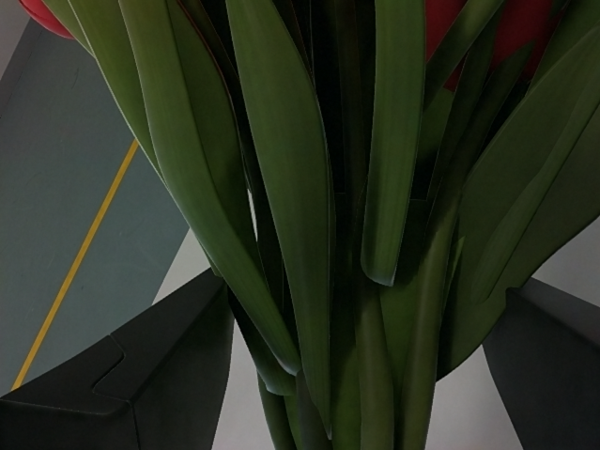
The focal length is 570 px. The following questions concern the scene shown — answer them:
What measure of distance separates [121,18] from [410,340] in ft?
0.230

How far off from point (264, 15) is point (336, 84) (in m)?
0.050

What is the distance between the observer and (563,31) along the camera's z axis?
3.29 inches

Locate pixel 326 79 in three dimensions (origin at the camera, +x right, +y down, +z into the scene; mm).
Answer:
(5, -28, 111)

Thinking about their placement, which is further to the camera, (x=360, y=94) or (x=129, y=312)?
(x=129, y=312)

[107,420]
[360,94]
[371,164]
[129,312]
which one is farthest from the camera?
[129,312]

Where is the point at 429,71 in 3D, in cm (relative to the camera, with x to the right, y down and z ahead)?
(1.8, -2.1, 7.9)

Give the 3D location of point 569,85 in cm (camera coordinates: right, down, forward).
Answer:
(3.9, -2.0, 8.2)

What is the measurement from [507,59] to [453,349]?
0.048m

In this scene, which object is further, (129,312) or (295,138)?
(129,312)

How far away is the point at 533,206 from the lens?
0.090 m

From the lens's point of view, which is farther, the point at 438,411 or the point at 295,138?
the point at 438,411

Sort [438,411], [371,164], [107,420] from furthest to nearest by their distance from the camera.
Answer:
[438,411]
[371,164]
[107,420]

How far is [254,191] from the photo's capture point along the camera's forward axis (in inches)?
3.98

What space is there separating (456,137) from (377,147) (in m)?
0.020

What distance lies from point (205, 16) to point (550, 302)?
73mm

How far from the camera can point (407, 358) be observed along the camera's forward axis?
93 millimetres

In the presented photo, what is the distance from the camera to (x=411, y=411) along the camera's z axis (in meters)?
0.092

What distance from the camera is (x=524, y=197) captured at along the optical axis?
0.295 feet

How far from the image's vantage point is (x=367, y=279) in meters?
0.093

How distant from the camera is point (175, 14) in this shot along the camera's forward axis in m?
0.093

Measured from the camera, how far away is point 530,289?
0.304 ft

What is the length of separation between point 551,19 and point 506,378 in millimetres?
57
